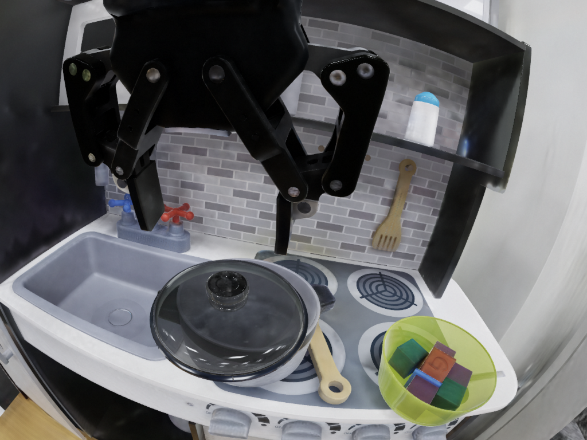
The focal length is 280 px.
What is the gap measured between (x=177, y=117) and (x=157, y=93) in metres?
0.014

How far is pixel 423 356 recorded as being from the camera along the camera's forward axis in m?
0.220

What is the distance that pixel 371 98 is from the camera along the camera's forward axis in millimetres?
86

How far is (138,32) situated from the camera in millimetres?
76

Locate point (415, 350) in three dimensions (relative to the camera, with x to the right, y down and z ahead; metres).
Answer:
(0.117, 0.126, 0.226)

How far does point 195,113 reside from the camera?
9.9 cm

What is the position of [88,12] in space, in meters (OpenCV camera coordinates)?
(-0.267, -0.271, 0.214)

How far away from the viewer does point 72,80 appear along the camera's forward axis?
0.086m

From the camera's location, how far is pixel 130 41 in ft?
0.257

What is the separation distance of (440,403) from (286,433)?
14.3 centimetres

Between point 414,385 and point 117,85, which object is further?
point 117,85

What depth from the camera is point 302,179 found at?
11.2 centimetres

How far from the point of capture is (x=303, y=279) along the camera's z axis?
26.4 cm

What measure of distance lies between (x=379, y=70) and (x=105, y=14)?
0.362 metres

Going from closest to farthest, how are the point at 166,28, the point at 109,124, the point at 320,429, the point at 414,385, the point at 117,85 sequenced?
the point at 166,28, the point at 109,124, the point at 414,385, the point at 320,429, the point at 117,85

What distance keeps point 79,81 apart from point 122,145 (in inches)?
1.54

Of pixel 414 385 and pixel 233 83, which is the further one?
pixel 414 385
